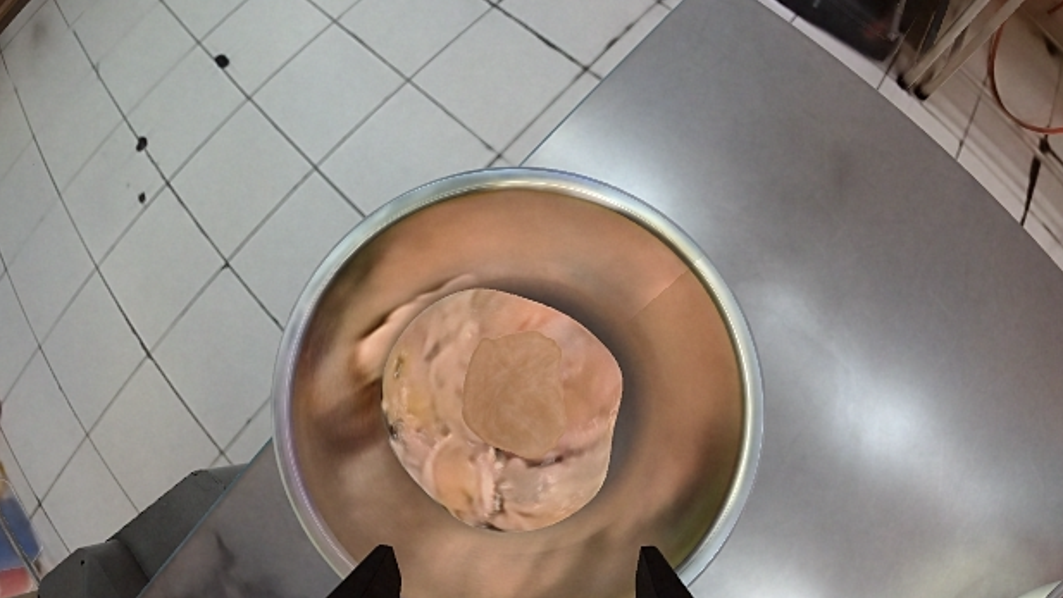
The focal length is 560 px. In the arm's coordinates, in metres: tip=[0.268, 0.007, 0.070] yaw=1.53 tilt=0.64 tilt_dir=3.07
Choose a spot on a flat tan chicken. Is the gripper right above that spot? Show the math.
Flat tan chicken: pixel (505, 386)
Where the gripper would land: (525, 490)
Error right in the picture ≈ -0.008 m
Error up in the picture ≈ 0.043 m
Picture right, in the arm's axes = (cos(yaw), sin(yaw)) = (cos(1.53), sin(1.53)) = (0.041, 0.999)
Picture up, in the arm's axes = (-sin(yaw), cos(yaw)) = (-0.999, 0.041)
Move = error right × picture right + error up × picture up = -0.008 × (0.041, 0.999) + 0.043 × (-0.999, 0.041) = (-0.043, -0.006) m
Goal = tip + move = (0.268, 0.007) + (-0.043, -0.006) = (0.225, 0.001) m
Length of the move = √((-0.043)² + (-0.006)²) = 0.043 m
Lined up (within 0.02 m)? 0.043 ≥ 0.02, so no
